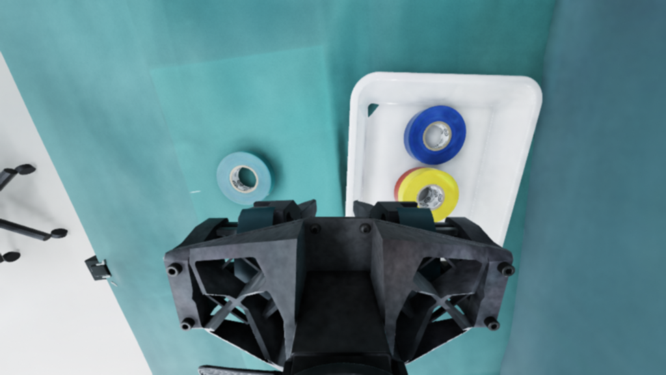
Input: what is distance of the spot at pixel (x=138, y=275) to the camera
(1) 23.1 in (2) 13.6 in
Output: (2)
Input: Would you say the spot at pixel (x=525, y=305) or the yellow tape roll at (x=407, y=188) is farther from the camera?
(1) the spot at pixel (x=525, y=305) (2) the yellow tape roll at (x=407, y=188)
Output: (1)
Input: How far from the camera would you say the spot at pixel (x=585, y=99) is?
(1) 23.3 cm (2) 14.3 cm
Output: (1)
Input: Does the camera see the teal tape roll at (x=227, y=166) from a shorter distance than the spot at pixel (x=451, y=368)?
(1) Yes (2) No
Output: (1)
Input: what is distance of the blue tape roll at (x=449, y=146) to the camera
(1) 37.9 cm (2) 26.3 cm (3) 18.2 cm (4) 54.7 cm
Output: (2)
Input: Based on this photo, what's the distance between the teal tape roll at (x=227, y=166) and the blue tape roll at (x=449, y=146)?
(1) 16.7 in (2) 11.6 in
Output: (2)
